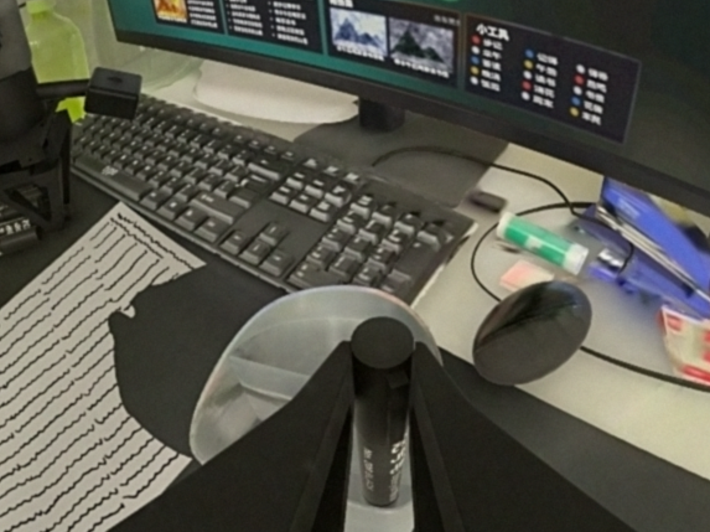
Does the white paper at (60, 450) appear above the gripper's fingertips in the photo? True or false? False.
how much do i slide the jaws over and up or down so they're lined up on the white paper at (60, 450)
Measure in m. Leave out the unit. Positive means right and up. [-0.20, -0.14]
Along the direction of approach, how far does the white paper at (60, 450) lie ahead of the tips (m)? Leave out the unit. 0.05
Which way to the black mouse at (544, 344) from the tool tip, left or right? right
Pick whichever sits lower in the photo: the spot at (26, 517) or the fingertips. The spot at (26, 517).
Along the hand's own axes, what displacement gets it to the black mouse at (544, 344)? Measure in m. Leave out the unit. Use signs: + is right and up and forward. [0.09, -0.09, 0.12]
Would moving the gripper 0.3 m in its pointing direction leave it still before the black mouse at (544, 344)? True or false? False.
